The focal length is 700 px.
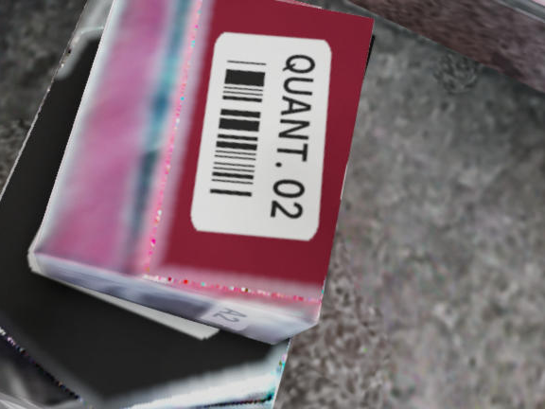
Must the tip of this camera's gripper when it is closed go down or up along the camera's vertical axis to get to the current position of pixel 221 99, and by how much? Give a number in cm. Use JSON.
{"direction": "up", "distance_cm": 2.6}

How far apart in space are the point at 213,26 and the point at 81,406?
0.124 m

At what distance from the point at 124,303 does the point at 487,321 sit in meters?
0.177

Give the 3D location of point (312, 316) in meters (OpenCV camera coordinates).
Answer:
(0.011, 0.031, 0.192)

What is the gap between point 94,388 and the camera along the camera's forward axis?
205 mm

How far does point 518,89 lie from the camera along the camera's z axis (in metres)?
0.353

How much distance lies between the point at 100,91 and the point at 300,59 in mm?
63

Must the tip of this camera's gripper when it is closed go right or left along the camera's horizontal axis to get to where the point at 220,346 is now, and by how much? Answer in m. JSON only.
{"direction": "left", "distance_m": 0.020}

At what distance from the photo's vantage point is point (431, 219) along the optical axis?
33.2 centimetres

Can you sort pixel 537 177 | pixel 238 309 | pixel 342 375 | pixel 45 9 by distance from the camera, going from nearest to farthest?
pixel 238 309
pixel 342 375
pixel 537 177
pixel 45 9

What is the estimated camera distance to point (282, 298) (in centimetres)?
19.3

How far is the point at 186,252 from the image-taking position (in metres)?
0.198

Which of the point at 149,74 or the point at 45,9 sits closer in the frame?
the point at 149,74

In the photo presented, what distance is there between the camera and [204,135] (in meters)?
0.210

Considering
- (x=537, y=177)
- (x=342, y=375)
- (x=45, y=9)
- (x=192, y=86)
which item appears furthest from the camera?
(x=45, y=9)

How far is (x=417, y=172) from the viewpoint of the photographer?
13.39 inches

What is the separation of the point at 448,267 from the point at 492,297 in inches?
0.93

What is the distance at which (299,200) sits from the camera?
0.203 meters

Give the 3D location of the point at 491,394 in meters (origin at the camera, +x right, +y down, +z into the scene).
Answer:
(0.095, 0.083, 0.304)

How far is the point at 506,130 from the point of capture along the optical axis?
0.346 m

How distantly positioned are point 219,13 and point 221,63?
0.061ft

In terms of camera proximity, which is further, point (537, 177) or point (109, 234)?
point (537, 177)

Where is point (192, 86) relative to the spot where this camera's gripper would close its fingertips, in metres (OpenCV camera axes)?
(-0.029, -0.030, 0.084)

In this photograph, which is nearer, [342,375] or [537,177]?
[342,375]

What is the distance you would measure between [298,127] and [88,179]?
0.212ft

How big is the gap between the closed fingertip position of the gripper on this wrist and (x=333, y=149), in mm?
79

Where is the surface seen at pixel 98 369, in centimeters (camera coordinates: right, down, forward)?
(-5.2, 4.9, 20.7)
